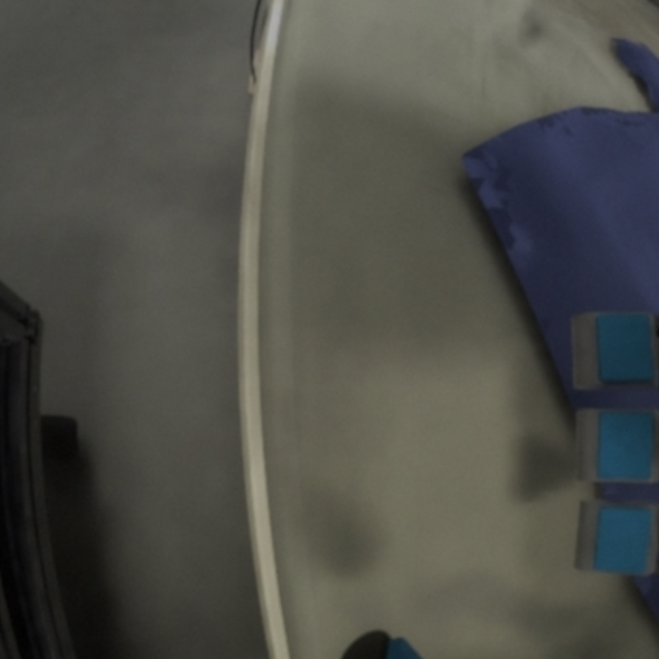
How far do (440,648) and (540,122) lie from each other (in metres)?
0.27

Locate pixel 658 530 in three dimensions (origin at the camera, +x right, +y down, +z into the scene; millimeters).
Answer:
(107, 64, 107)

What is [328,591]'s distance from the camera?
0.14 metres

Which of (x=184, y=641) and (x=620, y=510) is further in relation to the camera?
(x=184, y=641)

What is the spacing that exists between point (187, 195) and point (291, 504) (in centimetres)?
57.8

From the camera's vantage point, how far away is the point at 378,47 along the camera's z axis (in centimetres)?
21.6

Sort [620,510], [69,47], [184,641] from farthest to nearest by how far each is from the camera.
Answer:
[69,47] > [184,641] > [620,510]

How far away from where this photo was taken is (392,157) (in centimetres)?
19.6

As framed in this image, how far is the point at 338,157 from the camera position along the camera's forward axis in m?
0.19

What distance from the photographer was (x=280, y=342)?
0.17 m

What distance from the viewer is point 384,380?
0.17m

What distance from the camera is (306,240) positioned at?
0.18 metres

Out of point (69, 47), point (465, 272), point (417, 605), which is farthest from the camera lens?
point (69, 47)

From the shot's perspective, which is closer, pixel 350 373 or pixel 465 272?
pixel 350 373

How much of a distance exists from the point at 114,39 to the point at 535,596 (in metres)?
1.00

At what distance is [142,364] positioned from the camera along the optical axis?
0.56 metres

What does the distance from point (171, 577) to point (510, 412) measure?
0.51 m

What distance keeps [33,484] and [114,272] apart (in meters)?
0.36

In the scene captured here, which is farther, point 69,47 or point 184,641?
point 69,47

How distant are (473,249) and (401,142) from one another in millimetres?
62

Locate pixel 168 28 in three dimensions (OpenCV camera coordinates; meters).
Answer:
(-0.332, -0.586, 0.709)

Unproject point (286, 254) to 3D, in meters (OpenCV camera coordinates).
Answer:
(-0.018, -0.030, 0.180)

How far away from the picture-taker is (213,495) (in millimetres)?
533
